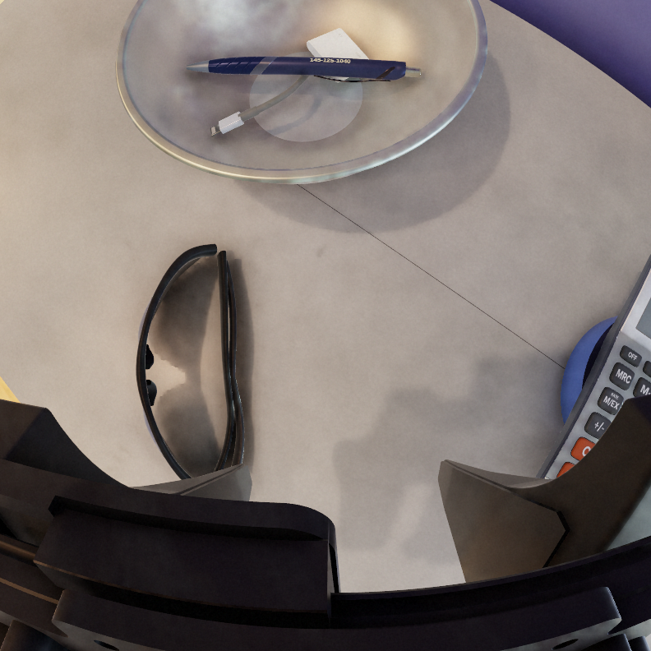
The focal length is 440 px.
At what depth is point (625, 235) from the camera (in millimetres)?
235

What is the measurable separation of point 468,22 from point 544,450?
0.242 m

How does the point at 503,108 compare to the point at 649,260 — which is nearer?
the point at 649,260

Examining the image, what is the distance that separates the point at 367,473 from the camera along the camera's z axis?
0.750 ft

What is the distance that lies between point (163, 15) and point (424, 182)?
0.190 metres

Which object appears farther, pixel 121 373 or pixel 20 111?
pixel 20 111

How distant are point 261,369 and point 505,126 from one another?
214mm

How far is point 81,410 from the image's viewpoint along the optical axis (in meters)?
0.238

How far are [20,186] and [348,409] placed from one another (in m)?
0.274

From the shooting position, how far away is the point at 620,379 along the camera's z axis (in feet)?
0.610

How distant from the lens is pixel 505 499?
0.091 metres

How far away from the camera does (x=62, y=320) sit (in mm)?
244

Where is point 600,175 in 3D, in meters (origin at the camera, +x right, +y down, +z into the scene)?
(0.185, -0.094, 0.240)

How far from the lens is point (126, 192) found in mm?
251

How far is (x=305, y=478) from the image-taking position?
23.0 cm

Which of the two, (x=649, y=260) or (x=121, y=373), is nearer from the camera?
(x=649, y=260)

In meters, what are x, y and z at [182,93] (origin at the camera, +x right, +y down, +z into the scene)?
(-0.089, -0.135, 0.227)
